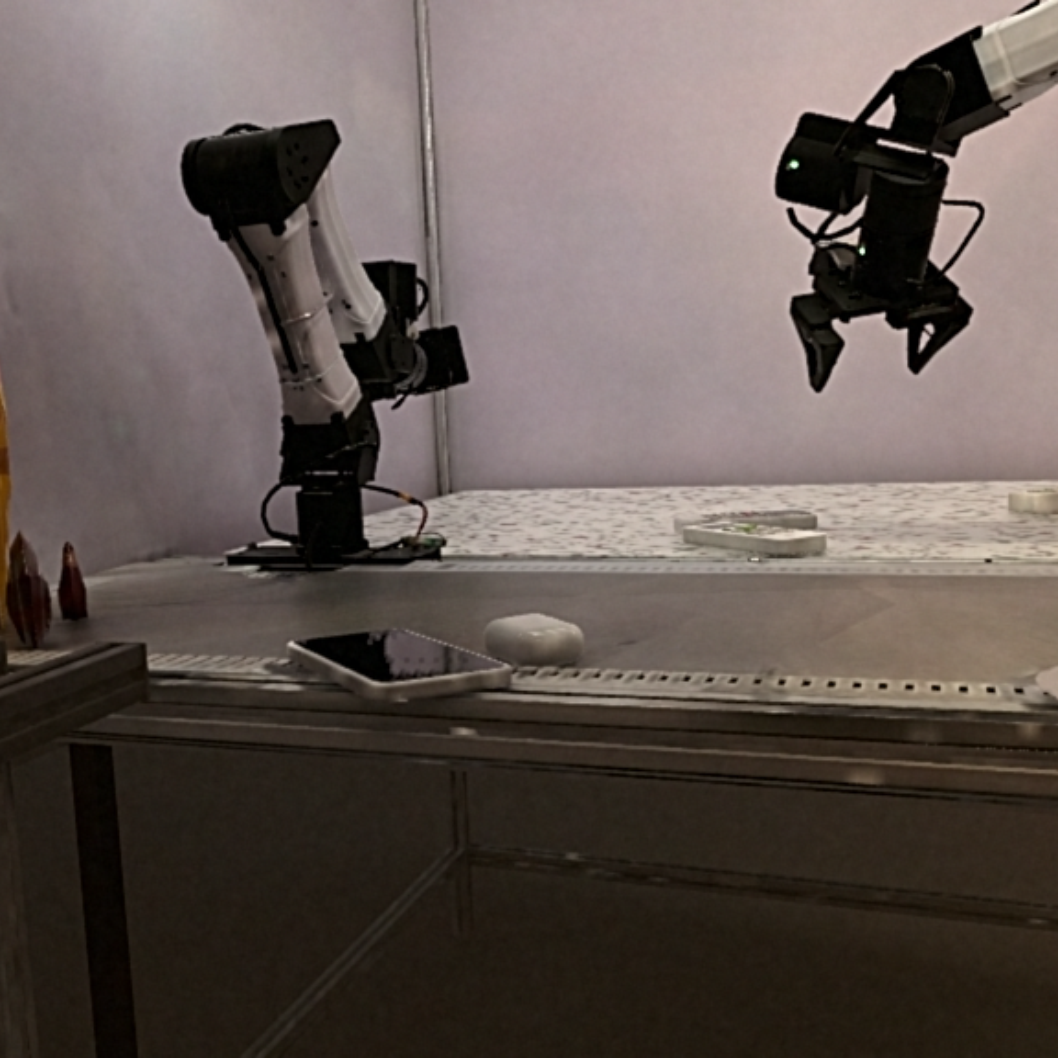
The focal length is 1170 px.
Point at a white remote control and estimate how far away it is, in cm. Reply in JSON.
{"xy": [702, 537], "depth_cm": 107.8}
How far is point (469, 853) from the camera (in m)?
1.961
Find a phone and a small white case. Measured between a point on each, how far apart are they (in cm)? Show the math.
Phone: pixel (423, 662), depth ≈ 58.7 cm
Small white case: pixel (557, 640), depth ≈ 62.5 cm
Offset across the image ≈ 7.2 cm
Depth offset = 62.5 - 58.7 = 3.8 cm
Total distance = sqrt(offset across the image^2 + depth offset^2) = sqrt(7.2^2 + 3.8^2) = 8.1 cm
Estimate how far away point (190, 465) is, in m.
1.264
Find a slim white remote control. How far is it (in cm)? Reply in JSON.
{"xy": [1040, 500], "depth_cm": 119.2}
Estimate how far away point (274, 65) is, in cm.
143.6
